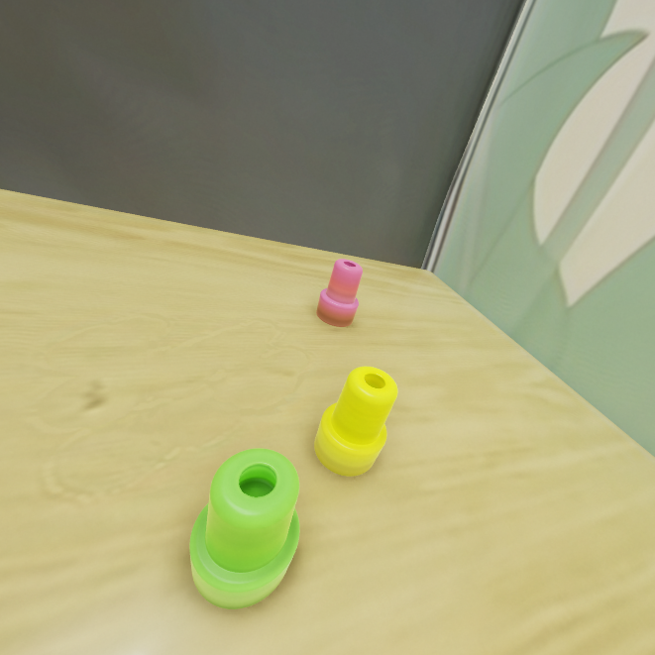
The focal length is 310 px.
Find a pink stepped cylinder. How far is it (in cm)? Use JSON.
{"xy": [341, 289], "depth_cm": 18.9}
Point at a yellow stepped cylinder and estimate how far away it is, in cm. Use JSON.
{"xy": [361, 398], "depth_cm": 9.8}
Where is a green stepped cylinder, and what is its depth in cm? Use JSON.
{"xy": [231, 569], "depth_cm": 6.9}
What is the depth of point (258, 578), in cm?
7.0
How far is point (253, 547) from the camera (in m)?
0.064
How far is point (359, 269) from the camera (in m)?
0.187
